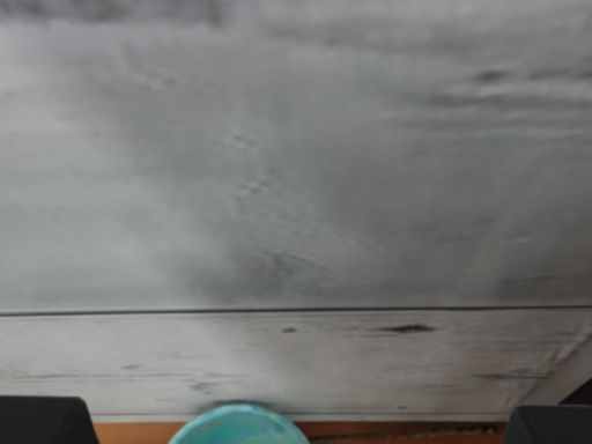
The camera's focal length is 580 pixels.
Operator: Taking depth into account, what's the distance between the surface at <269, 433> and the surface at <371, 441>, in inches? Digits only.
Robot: 1.7
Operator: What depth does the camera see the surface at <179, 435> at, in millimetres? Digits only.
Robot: 199
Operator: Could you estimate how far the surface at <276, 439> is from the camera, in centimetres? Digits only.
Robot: 21.9
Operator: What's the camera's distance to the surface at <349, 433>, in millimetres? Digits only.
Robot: 233
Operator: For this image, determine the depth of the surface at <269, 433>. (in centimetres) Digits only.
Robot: 21.6
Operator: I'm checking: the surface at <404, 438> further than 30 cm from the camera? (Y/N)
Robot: N
